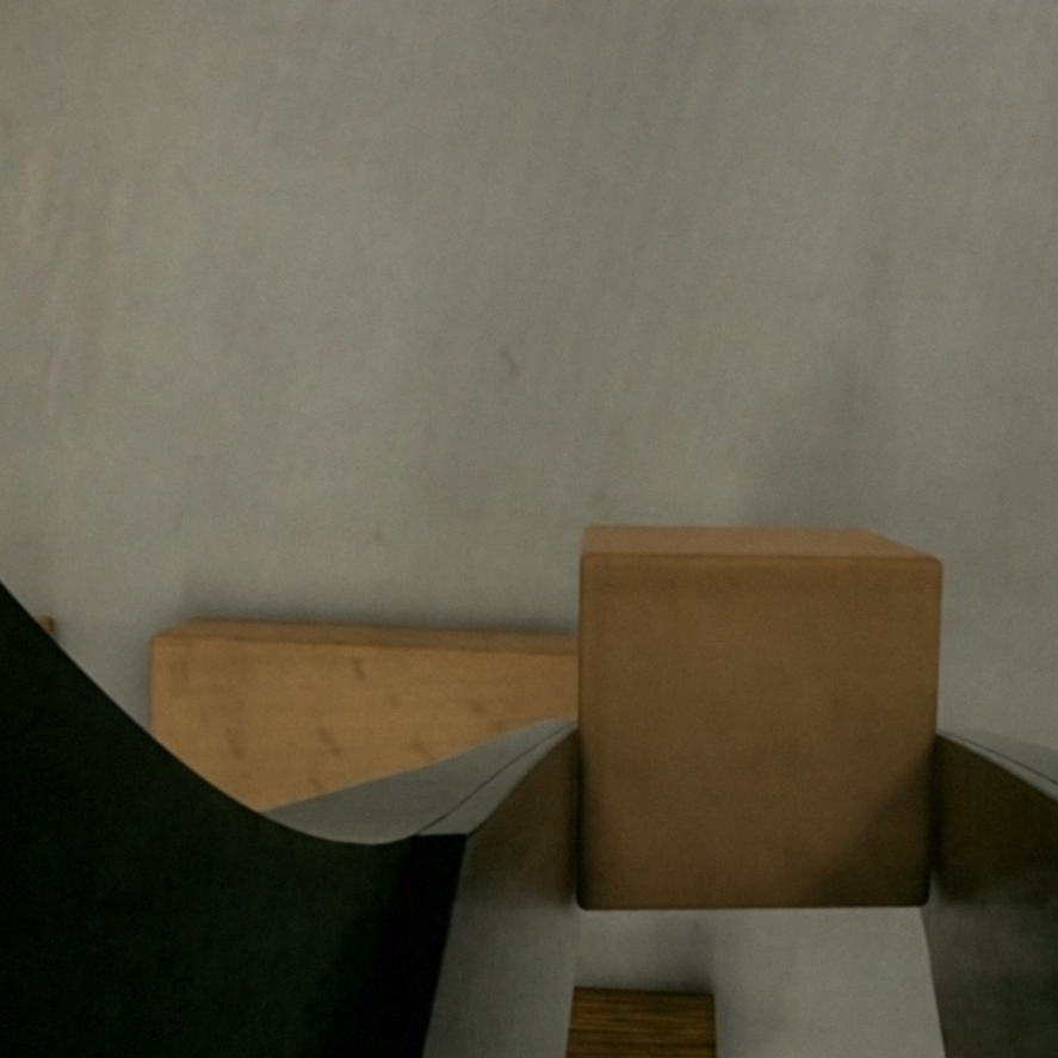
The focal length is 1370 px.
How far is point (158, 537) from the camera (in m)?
0.19
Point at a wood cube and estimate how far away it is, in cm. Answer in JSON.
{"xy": [779, 724], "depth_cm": 11.3}
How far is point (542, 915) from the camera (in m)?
0.10
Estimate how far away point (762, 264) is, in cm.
18.7
